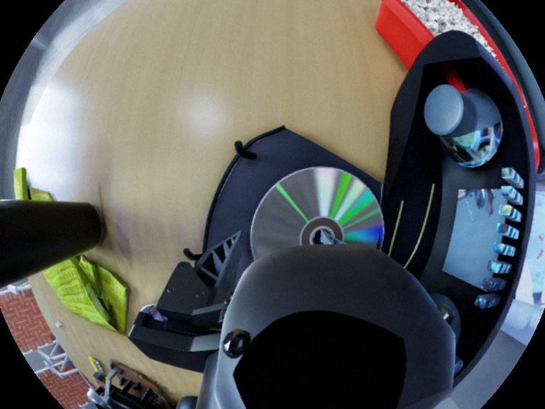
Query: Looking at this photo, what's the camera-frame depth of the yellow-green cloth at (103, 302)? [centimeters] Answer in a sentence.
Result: The yellow-green cloth at (103, 302) sits about 17.4 cm away.
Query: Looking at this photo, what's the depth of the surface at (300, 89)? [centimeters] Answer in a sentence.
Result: The surface at (300, 89) sits about 16.7 cm away.
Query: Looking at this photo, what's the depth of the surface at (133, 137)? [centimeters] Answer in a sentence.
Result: The surface at (133, 137) sits about 16.9 cm away.
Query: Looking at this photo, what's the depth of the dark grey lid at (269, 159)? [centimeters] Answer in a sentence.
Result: The dark grey lid at (269, 159) sits about 16.3 cm away.
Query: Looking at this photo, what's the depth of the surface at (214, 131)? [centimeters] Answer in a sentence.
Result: The surface at (214, 131) sits about 16.9 cm away.
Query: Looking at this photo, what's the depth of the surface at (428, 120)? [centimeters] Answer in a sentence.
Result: The surface at (428, 120) sits about 12.0 cm away.
